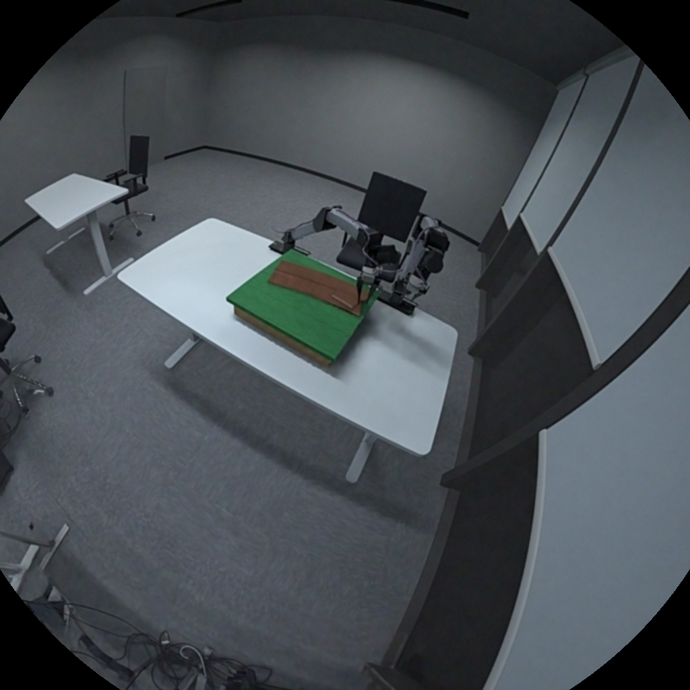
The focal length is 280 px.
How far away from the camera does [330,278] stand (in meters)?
1.212

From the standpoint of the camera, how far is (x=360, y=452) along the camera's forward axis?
162.1cm

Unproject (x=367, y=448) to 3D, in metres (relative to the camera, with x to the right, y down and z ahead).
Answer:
(0.138, 0.630, 1.648)

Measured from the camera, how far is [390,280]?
6.579 feet

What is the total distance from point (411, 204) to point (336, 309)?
54.86 inches

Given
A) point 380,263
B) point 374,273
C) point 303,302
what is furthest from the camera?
point 303,302

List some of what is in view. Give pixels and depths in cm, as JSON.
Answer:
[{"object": "board", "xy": [326, 335], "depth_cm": 101.0}]

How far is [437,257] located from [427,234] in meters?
0.112

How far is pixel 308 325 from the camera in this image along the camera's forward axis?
102.1cm

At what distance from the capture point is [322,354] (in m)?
0.968

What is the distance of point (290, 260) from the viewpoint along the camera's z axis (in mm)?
1246

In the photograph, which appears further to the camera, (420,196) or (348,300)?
(420,196)

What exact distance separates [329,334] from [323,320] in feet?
0.231

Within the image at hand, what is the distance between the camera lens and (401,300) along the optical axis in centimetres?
132.9

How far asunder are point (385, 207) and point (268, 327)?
154.8 cm

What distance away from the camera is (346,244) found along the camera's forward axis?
213.3 centimetres

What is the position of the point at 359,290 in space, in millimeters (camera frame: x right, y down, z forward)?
(54, -203, 1049)
